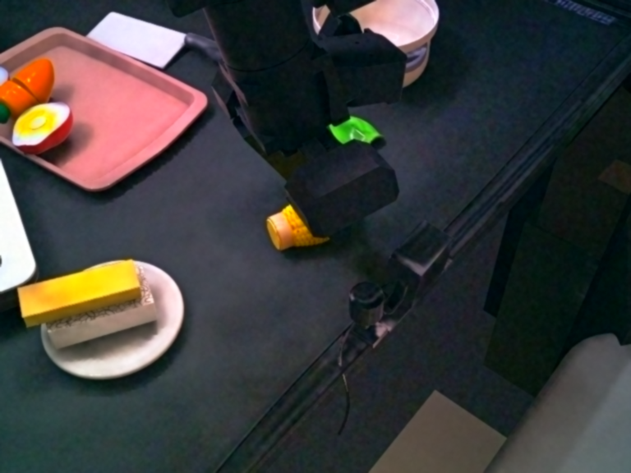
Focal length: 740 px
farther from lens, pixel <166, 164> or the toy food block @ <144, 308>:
pixel <166, 164>
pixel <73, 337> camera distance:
50.4cm
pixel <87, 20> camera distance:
78.5cm
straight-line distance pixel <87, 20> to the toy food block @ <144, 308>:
41.1cm
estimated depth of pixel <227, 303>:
54.2cm
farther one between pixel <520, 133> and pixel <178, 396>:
pixel <520, 133>
